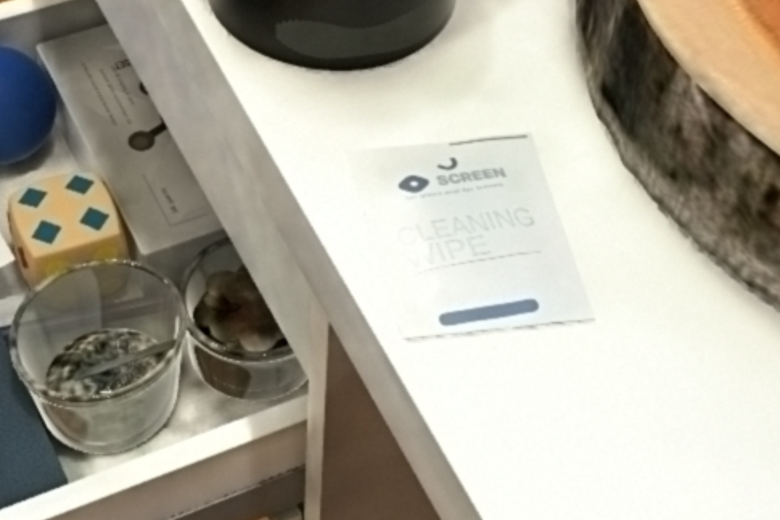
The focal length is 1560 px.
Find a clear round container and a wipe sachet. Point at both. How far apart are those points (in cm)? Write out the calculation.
Clear round container: at (86, 293), depth ≈ 76.3 cm
Wipe sachet: at (494, 203), depth ≈ 53.8 cm
Offset across the image ≈ 18.8 cm
Depth offset = 76.3 - 53.8 = 22.5 cm
Distance = sqrt(offset across the image^2 + depth offset^2) = sqrt(18.8^2 + 22.5^2) = 29.3 cm
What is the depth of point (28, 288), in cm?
81.7
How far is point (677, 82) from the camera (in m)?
0.507
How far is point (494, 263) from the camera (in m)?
0.522
